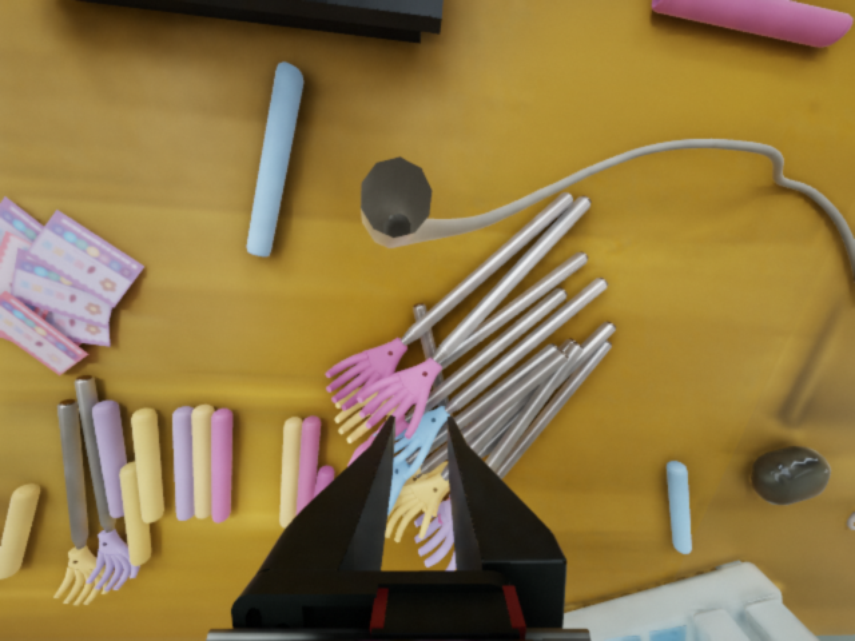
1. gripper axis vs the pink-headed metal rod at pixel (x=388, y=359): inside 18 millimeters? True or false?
false
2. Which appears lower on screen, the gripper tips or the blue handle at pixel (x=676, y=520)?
the blue handle at pixel (x=676, y=520)
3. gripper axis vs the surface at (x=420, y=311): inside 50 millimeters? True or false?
false
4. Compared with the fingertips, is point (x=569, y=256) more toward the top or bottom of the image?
top
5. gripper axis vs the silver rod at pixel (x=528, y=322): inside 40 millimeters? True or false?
false
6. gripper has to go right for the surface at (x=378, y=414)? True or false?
false
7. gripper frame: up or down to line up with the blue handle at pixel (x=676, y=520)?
down
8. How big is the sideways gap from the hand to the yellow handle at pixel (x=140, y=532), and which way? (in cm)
left: 23.4
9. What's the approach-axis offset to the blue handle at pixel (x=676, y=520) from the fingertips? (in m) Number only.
0.091
